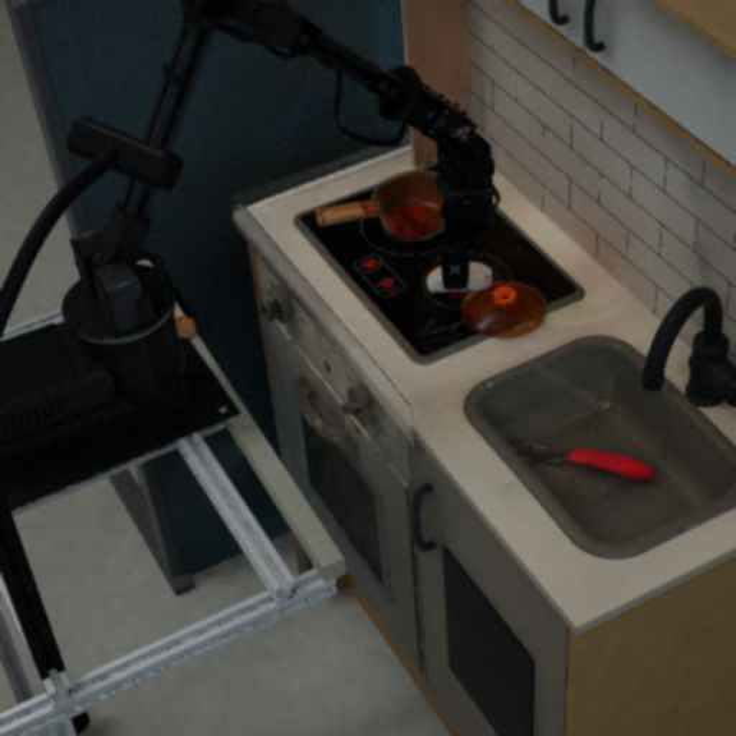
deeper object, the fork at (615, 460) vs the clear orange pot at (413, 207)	The clear orange pot.
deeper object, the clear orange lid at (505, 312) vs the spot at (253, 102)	The spot at (253, 102).
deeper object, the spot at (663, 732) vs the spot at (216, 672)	The spot at (216, 672).
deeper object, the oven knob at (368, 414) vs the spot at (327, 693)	The spot at (327, 693).
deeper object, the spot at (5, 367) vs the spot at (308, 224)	The spot at (308, 224).
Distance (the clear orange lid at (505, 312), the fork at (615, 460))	0.2 m.
